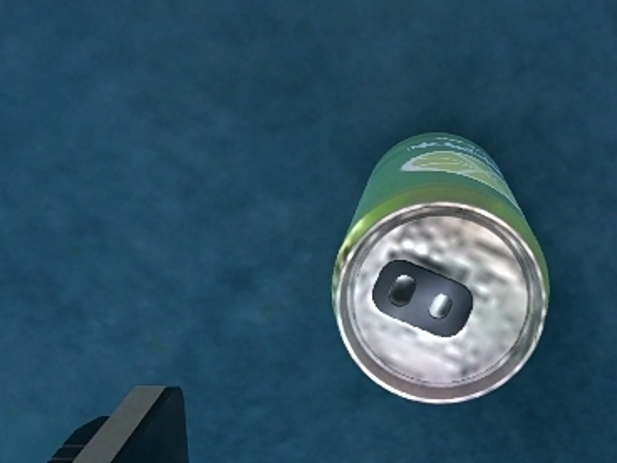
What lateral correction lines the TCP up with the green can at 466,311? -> 0.7 cm to the right
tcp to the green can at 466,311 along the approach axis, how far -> around 7.2 cm
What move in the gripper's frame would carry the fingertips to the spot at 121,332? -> 13.0 cm to the left, 5.6 cm down, 21.4 cm forward
